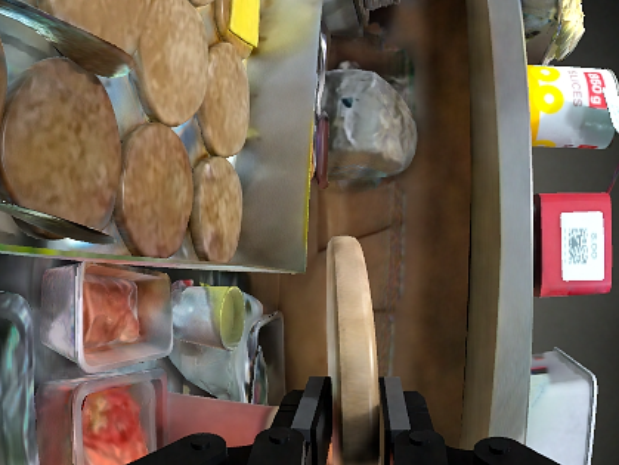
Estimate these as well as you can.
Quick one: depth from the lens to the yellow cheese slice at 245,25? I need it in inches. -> 17.3
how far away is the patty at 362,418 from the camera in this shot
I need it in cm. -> 12.8
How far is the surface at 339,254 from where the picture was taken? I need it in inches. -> 6.1
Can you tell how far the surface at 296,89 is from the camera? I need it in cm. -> 47.2
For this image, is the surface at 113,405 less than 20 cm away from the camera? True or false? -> false
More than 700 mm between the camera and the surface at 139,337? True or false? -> false
